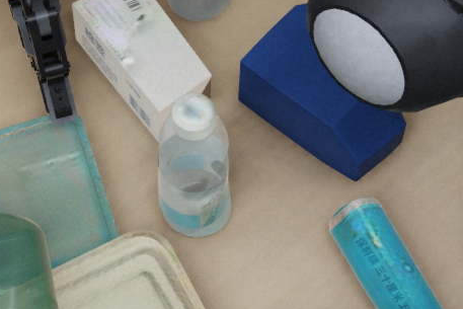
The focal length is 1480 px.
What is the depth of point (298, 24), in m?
1.25
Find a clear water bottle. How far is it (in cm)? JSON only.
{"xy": [188, 196], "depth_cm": 115.1}
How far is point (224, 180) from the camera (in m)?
1.16
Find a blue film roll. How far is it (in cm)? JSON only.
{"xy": [390, 296], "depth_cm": 114.9}
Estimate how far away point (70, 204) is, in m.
1.21
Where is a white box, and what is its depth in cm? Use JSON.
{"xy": [151, 51], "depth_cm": 124.6}
